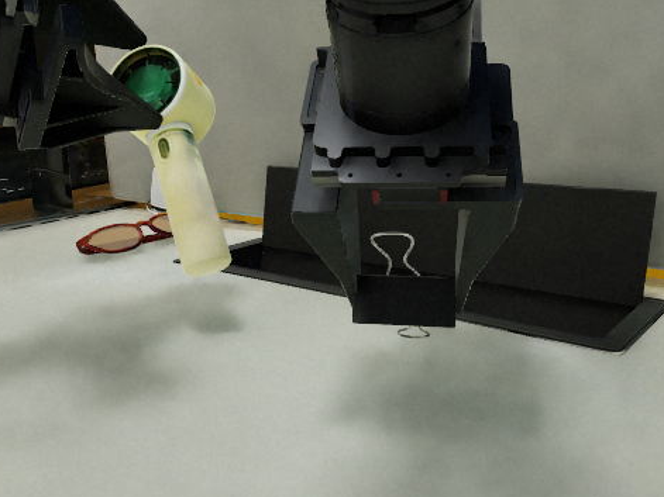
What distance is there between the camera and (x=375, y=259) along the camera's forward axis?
61.8 centimetres

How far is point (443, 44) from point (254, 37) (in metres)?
0.491

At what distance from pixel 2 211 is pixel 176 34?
32.6 cm

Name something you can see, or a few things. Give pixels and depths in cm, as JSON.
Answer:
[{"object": "black binder clip", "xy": [375, 296], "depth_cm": 34.4}, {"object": "black rectangular tray", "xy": [623, 338], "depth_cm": 41.5}, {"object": "red glasses", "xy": [120, 240], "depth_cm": 67.0}]

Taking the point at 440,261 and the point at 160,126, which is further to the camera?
the point at 440,261

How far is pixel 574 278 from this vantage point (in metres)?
0.510

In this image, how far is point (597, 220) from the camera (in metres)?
0.499

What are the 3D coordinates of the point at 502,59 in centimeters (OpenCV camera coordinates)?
(13.8, -15.2, 55.9)

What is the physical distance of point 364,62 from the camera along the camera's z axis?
26.6 centimetres

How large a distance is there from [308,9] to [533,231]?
312 mm

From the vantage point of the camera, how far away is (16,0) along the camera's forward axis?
32.4cm

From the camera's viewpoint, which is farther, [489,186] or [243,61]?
[243,61]

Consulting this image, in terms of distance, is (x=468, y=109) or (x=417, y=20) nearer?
(x=417, y=20)

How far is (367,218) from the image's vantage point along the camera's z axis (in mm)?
623

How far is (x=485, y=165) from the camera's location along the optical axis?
27.9cm

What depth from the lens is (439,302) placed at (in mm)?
337

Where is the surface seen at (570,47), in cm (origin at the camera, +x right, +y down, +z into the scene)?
(18.1, -15.3, 52.5)

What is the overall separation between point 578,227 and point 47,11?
15.16 inches
